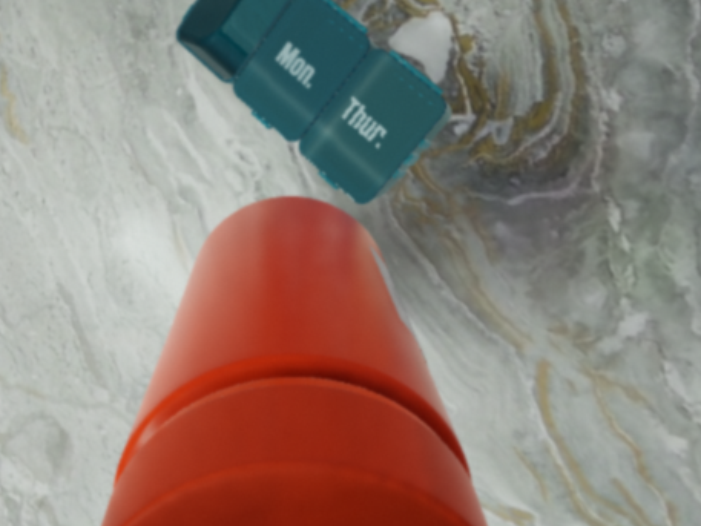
The distance of the spot at 450,462 from the teal pill organizer near 287,77 is about 5.6 inches.
The distance of the spot at 413,456 from the spot at 562,439 is about 5.9 inches.
The distance of the spot at 62,394 from the spot at 123,161 is about 3.9 inches.
The distance of the spot at 140,279 from the spot at 171,299 is about 0.6 inches.
Out of the teal pill organizer near 287,77 and the spot at 123,161, the one further from the camera is the spot at 123,161.
The estimated depth of the spot at 171,299 from the camera is 9.6 inches.
